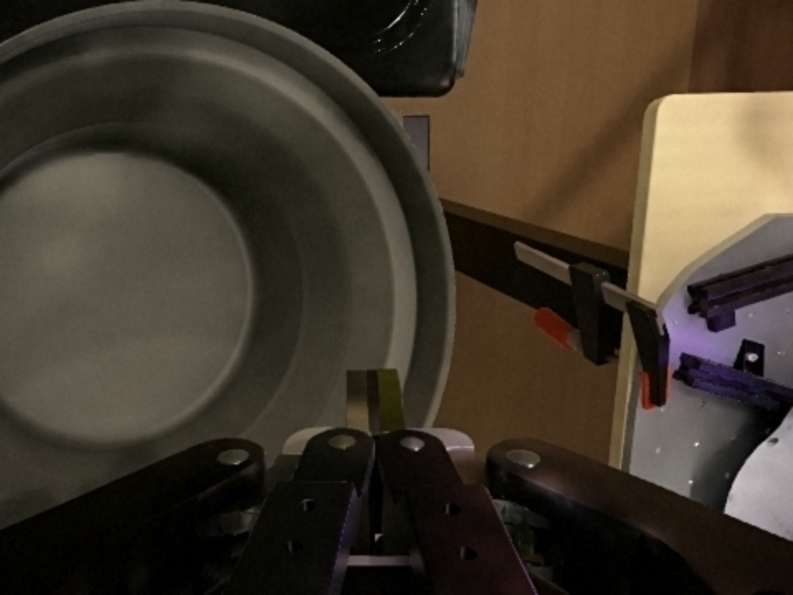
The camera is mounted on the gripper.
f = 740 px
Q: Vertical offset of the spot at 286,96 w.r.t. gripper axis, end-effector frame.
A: Up 2.8 in
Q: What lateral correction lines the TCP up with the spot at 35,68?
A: Left 4.2 in
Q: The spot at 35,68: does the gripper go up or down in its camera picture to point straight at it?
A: Up
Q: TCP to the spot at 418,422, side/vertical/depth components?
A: Right 0.9 in / down 2.4 in / forward 5.0 in
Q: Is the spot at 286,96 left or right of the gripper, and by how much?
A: Left 1.3 in
